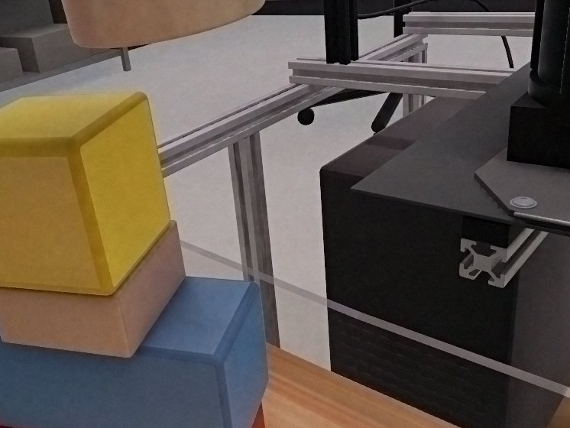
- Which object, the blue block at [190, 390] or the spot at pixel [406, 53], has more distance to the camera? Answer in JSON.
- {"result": "spot at pixel [406, 53]"}
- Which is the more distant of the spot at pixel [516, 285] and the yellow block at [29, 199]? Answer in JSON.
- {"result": "spot at pixel [516, 285]"}
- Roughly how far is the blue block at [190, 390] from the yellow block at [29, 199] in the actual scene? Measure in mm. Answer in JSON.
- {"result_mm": 47}
